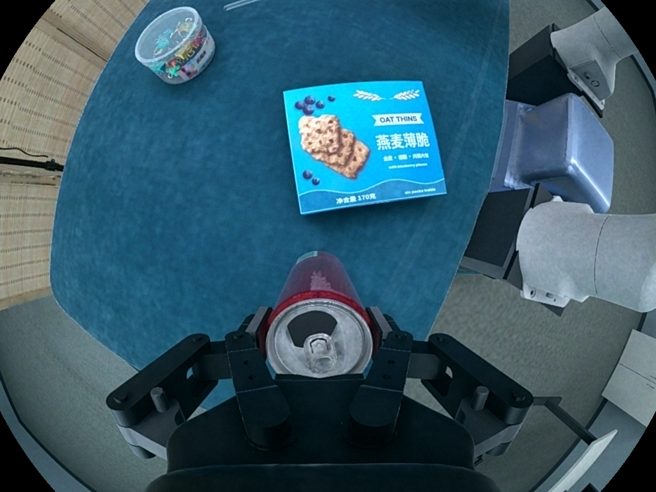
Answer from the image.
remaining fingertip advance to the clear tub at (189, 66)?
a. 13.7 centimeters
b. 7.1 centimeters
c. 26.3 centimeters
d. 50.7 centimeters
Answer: a. 13.7 centimeters
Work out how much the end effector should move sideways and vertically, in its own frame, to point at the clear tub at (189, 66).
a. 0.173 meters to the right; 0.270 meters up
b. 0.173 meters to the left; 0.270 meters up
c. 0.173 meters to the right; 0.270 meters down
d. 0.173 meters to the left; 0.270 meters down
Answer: b. 0.173 meters to the left; 0.270 meters up
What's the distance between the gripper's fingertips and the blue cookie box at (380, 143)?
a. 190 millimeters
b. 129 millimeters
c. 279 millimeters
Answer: a. 190 millimeters
